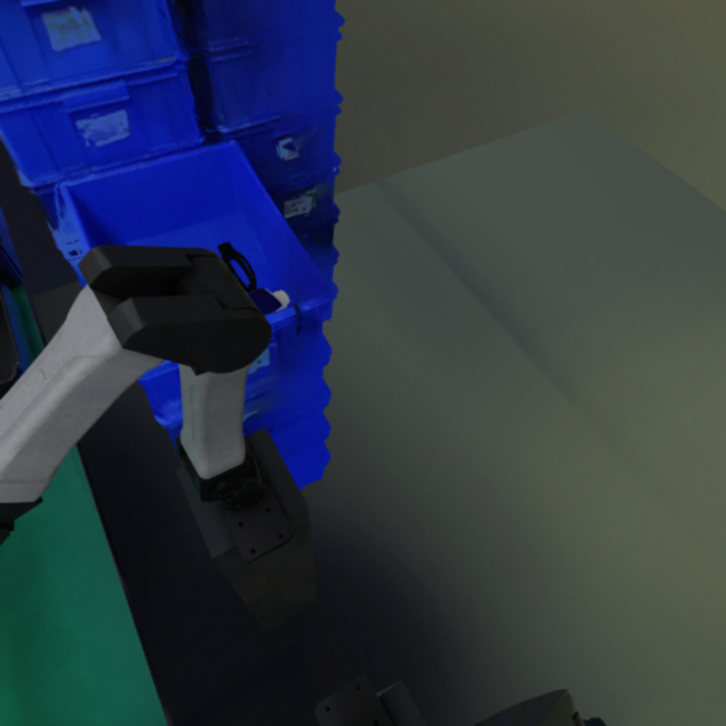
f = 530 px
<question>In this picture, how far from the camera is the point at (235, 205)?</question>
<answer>Approximately 119.4 cm.</answer>
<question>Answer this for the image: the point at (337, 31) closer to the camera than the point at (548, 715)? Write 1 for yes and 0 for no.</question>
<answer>0</answer>
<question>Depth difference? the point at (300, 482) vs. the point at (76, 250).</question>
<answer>Something like 32.9 cm.</answer>
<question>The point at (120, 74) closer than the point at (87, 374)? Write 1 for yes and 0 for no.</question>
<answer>0</answer>
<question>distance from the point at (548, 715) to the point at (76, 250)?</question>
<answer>Just about 120.1 cm.</answer>
